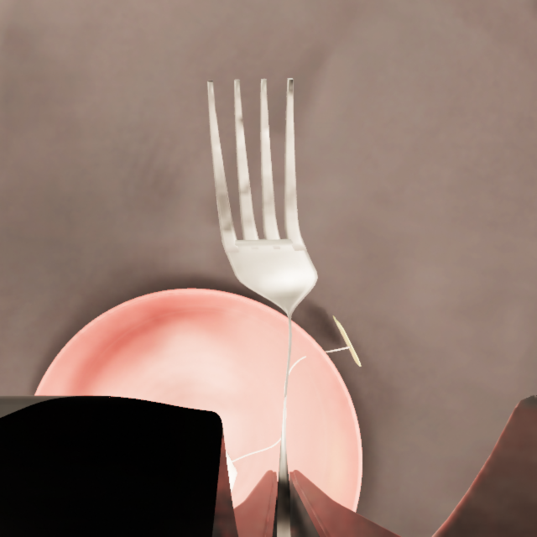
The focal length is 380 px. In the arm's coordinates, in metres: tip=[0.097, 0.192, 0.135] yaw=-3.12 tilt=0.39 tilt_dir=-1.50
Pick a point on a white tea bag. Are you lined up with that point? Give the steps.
White tea bag: at (232, 476)
Going straight down, the gripper lands at: (278, 378)
Offset right in the image ~ -0.025 m
Offset up in the image ~ -0.055 m
Image right, in the arm's axes = (cos(yaw), sin(yaw)) = (cos(-3.12), sin(-3.12)) = (-1.000, -0.022)
Image up, in the arm's axes = (-sin(yaw), cos(yaw)) = (0.022, -1.000)
Move = offset right * image right + offset up * image up = -0.025 * (-1.000, -0.022) + (-0.055) * (0.022, -1.000) = (0.024, 0.056) m
Goal = tip + move = (0.097, 0.192) + (0.024, 0.056) = (0.121, 0.248) m
Distance to move = sqrt(0.024**2 + 0.056**2) = 0.061 m
Lined up (within 0.02 m)? 0.061 >= 0.02, so no
